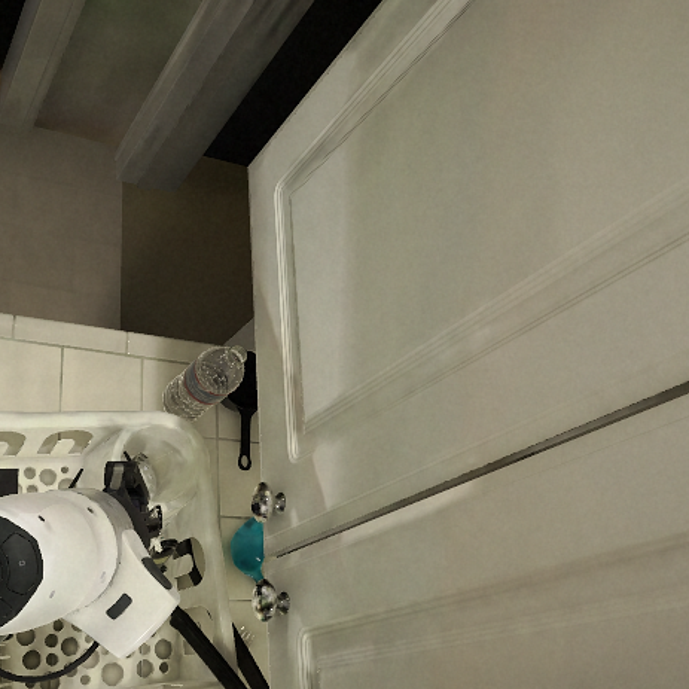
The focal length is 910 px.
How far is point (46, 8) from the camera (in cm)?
199.2
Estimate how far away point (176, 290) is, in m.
2.421
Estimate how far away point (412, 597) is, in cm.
55.0
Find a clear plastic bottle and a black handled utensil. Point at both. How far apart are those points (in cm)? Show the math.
Clear plastic bottle: pixel (207, 368), depth ≈ 112.9 cm
Black handled utensil: pixel (182, 618), depth ≈ 105.9 cm
Gap in the image plane ≈ 29.0 cm
Depth gap = 112.9 - 105.9 = 7.0 cm
Distance = √(gap in the image plane² + depth gap²) = √(29.0² + 7.0²) = 29.8 cm
